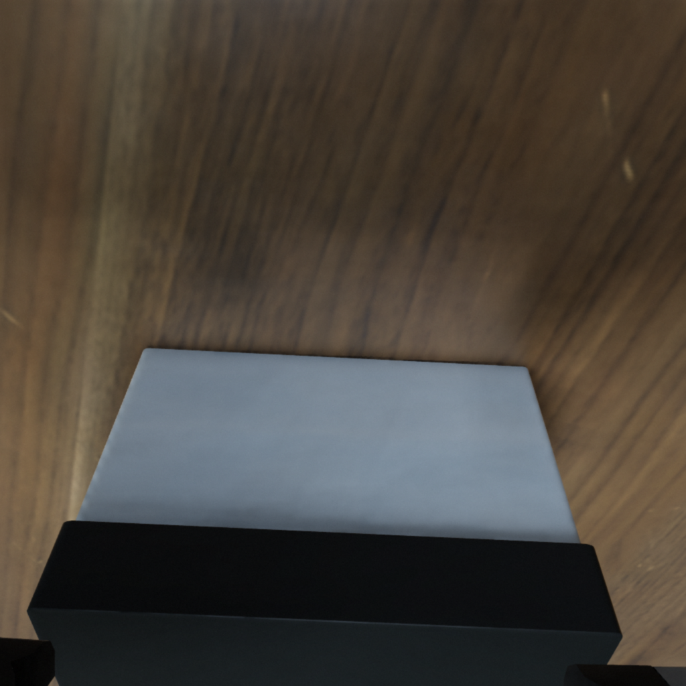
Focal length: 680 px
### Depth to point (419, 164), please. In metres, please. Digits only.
0.157

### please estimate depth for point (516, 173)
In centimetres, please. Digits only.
15.8

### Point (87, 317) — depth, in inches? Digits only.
7.3

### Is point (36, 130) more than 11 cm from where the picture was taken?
Yes.

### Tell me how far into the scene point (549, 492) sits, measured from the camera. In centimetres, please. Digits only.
15.7

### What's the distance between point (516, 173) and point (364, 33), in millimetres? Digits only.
47

